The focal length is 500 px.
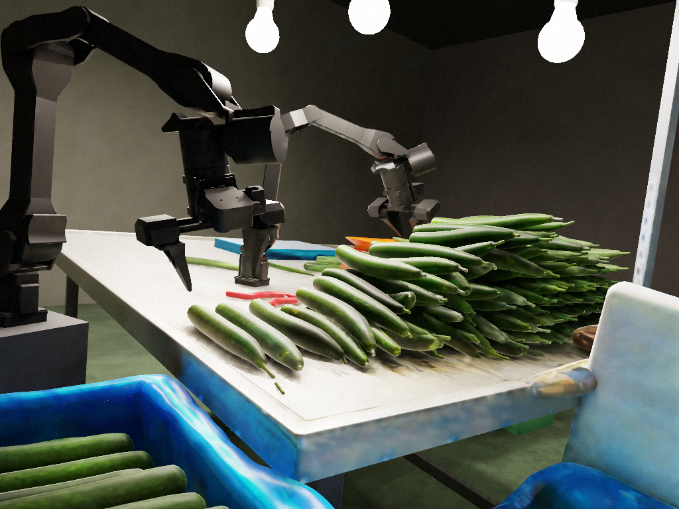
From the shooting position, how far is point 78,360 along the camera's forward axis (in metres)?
0.739

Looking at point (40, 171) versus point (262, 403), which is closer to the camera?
point (262, 403)

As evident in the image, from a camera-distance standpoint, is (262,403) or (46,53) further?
(46,53)

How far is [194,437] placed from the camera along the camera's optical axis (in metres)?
0.473

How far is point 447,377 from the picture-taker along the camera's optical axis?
65.6 centimetres

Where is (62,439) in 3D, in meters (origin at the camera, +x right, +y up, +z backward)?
(-0.298, -0.199, -0.534)

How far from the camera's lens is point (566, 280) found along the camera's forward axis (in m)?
0.972

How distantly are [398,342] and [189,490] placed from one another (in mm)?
358

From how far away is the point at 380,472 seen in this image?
6.350 ft

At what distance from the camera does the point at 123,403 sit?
1.855ft

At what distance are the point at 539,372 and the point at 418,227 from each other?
0.394m

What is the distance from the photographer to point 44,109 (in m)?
0.675

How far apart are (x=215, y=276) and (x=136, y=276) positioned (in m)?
0.194

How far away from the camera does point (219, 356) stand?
0.646 metres

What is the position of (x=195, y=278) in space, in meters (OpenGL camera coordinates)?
(-0.357, -0.058, -1.229)

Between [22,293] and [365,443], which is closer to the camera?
[365,443]

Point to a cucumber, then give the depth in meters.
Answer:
[366,334], 0.669 meters

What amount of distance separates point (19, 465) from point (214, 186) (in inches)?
13.79
